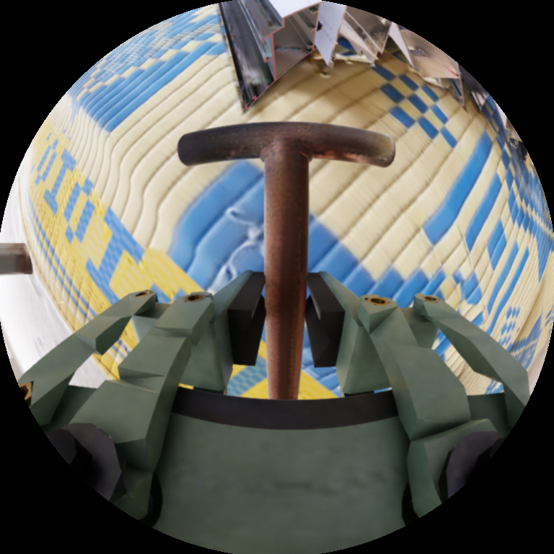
Could you tell me how far apart the brown hammer at [307, 142] and the spot at pixel [291, 282] really are (millimeters)? 66 mm
What is the depth value of the brown hammer at [307, 142] (millimeters)? 73 mm
Range to the spot at pixel [259, 418] (millimeters)? 20 mm
